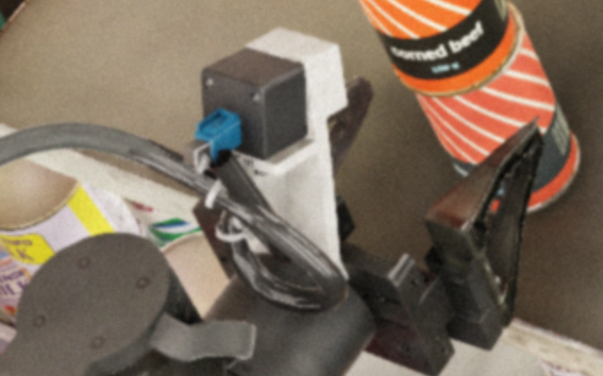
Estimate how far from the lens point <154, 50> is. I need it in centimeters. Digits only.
112.3
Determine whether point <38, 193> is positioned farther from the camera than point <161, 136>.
Yes
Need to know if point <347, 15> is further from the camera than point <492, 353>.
No
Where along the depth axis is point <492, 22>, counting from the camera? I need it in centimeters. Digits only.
89.8
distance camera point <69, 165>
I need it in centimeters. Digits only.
109.5
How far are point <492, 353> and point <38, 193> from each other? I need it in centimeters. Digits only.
27.3
